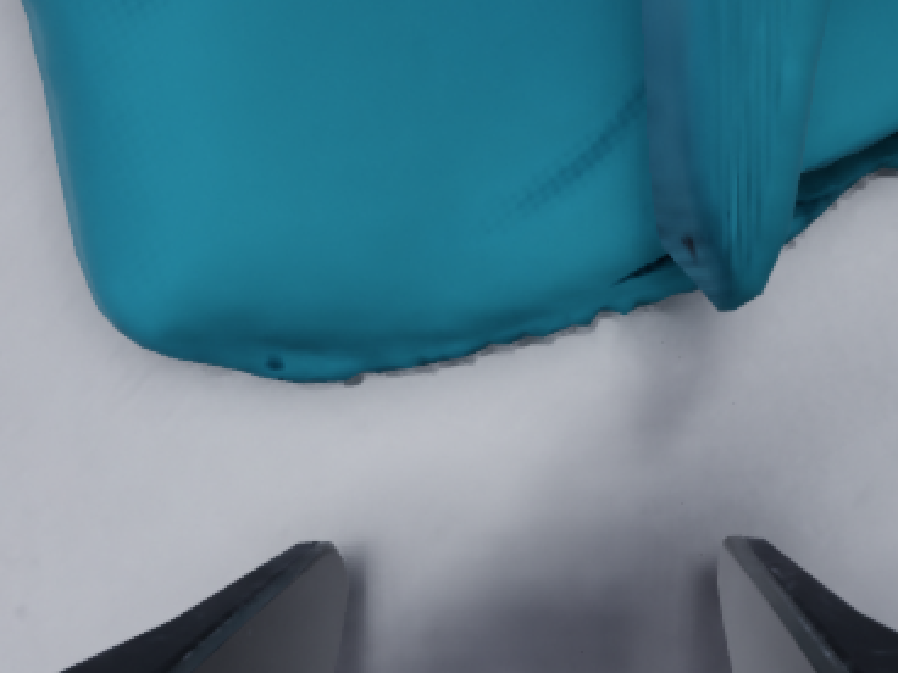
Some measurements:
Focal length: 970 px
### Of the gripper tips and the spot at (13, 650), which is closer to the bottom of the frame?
the spot at (13, 650)

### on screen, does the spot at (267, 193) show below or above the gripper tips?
above

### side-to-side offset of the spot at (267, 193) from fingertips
left by 0.045 meters

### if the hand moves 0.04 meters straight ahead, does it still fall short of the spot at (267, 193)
yes

